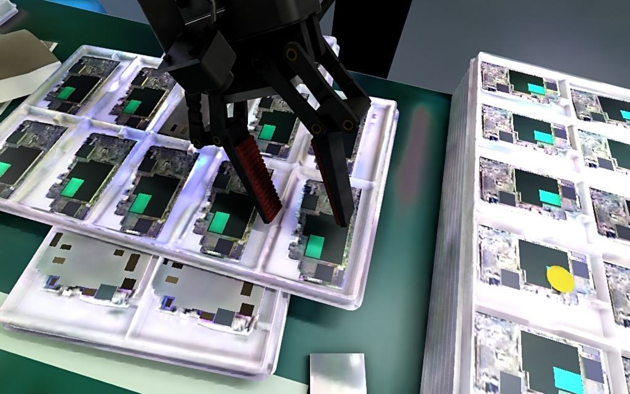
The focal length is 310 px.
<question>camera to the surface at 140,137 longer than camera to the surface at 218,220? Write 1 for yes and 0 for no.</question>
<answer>1</answer>
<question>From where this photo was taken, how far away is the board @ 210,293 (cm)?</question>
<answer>26 cm</answer>
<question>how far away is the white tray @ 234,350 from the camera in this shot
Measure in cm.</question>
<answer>24 cm</answer>
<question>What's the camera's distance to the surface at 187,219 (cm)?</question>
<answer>27 cm</answer>
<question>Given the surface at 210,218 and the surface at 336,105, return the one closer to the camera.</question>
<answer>The surface at 336,105</answer>
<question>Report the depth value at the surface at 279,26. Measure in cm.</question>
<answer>15 cm</answer>
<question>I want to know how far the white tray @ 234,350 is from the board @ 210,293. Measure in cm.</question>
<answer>5 cm</answer>
